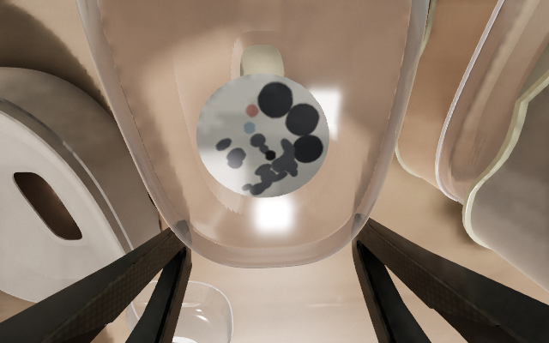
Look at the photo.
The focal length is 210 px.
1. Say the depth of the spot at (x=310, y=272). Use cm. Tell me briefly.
Approximately 17.6 centimeters.
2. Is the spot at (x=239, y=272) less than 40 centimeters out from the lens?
Yes
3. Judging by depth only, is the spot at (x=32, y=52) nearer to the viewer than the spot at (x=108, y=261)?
Yes
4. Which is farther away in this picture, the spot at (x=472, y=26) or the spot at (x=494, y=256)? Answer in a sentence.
I'd go with the spot at (x=494, y=256).
